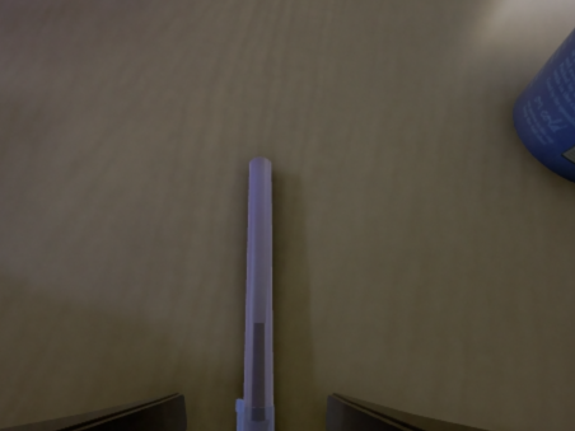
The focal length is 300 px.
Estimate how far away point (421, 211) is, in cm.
13.8
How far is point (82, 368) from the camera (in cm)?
11.2
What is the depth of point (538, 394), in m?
0.110
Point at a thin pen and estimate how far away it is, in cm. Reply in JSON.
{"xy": [260, 238], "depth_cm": 12.1}
